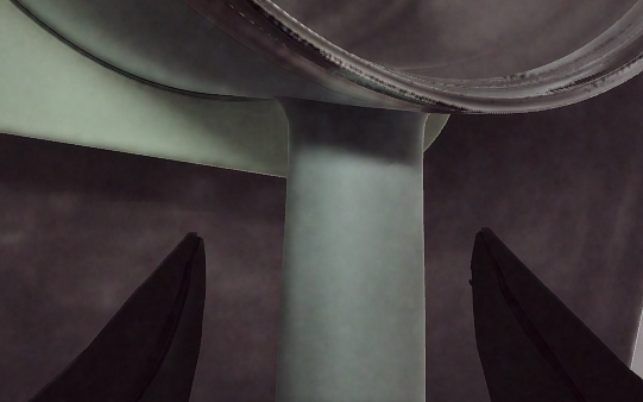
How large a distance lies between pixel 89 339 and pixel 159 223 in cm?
4.4

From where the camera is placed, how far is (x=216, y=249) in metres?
0.240

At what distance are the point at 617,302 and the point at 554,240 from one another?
0.068 m

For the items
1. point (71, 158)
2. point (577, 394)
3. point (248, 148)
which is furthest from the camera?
point (71, 158)

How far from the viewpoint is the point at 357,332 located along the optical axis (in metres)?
0.124

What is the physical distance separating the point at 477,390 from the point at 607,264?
105 mm

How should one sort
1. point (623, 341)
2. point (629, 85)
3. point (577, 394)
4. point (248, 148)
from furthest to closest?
1. point (623, 341)
2. point (629, 85)
3. point (248, 148)
4. point (577, 394)

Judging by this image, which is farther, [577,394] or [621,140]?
[621,140]

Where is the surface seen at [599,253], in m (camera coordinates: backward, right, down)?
(-0.359, 0.146, 0.028)

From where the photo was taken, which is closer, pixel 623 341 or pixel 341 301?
pixel 341 301

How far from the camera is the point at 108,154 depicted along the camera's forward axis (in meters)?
0.215

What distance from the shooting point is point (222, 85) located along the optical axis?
0.128 meters

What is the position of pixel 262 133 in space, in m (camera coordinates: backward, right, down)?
(-0.179, -0.016, -0.018)

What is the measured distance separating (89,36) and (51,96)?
23mm

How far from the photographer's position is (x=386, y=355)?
4.96 inches

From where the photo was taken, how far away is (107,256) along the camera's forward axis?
22.0 cm

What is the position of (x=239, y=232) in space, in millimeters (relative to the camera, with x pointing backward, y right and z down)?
(-244, -30, 11)

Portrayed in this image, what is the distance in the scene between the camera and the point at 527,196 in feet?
1.060

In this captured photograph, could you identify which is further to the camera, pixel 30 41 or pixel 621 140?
pixel 621 140

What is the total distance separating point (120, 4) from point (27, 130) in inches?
2.47

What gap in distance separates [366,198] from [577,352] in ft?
0.142

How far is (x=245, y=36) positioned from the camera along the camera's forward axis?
0.273 ft

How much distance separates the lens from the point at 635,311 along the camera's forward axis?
38.3 cm
